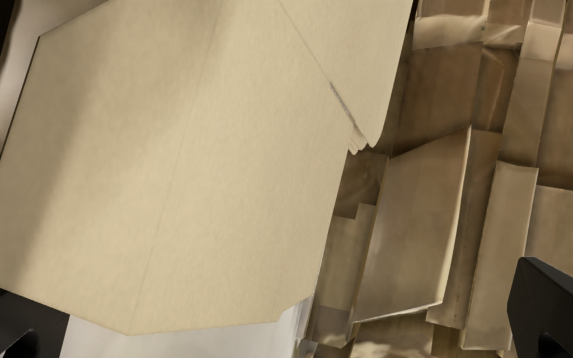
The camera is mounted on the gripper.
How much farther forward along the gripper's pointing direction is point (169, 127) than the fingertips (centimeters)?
1.9cm forward.
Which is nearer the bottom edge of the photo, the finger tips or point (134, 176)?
The finger tips are nearer the bottom of the photo than point (134, 176).
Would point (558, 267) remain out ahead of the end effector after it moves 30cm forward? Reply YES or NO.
NO
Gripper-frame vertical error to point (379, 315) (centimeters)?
You'd move 16.6cm down.
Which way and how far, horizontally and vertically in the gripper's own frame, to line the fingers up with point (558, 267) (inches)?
Shift 6.1in right and 5.5in down.
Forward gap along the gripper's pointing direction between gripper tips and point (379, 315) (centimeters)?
15.9cm forward.
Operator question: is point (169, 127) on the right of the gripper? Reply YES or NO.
NO
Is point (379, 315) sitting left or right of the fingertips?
My answer: right.
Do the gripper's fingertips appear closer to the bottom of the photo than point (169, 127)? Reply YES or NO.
YES.
